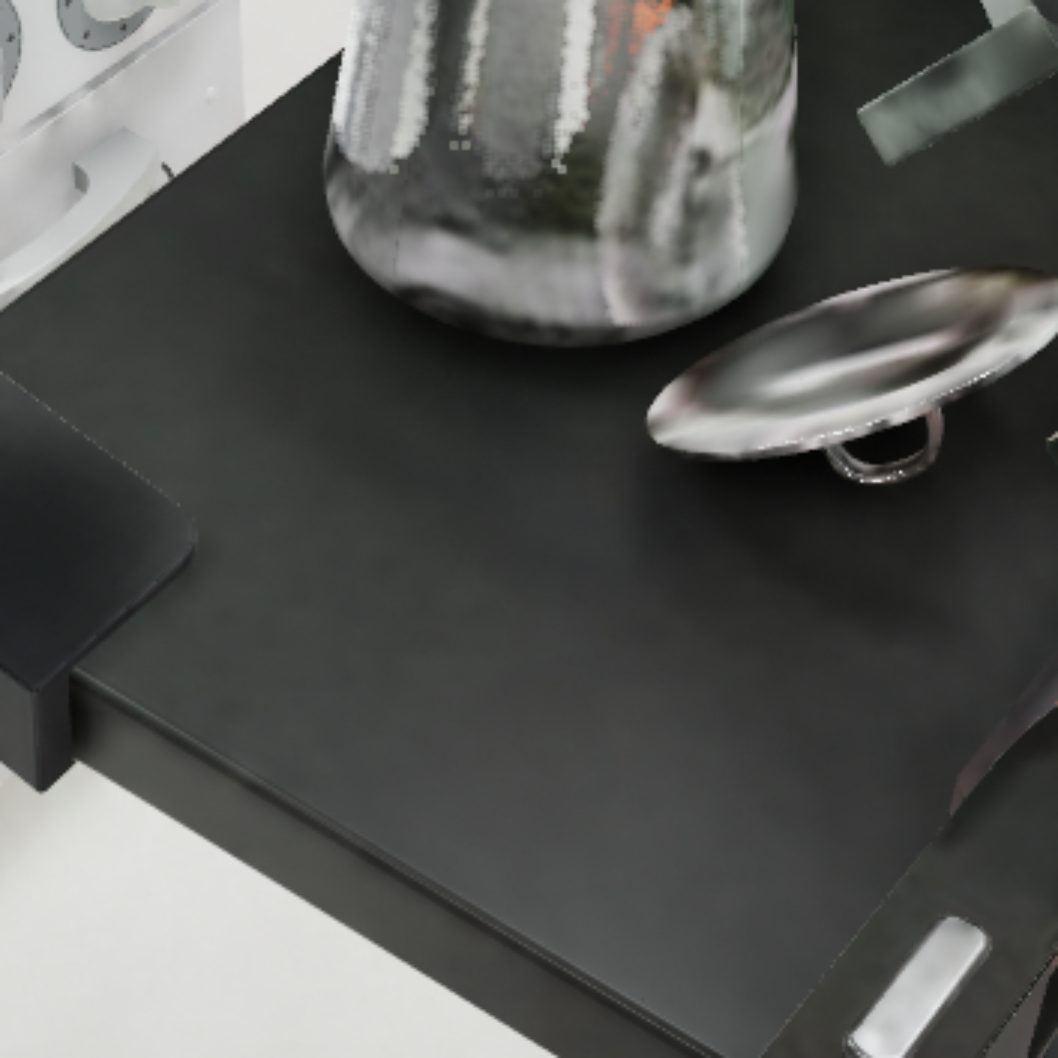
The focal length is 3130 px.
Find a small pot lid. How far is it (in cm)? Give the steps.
Pixel: (891, 355)
Opposite edges: (662, 450), (1057, 332)
Span in the image = sqrt((1057 - 662)**2 + (450 - 332)**2) = 412 px
Physical span ~ 4.8 cm
Distance from the camera = focal length * physical span / span in the image = 3130 * 4.8 / 412 = 36.5 cm
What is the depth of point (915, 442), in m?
0.39
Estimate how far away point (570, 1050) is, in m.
0.34
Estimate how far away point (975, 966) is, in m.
0.28
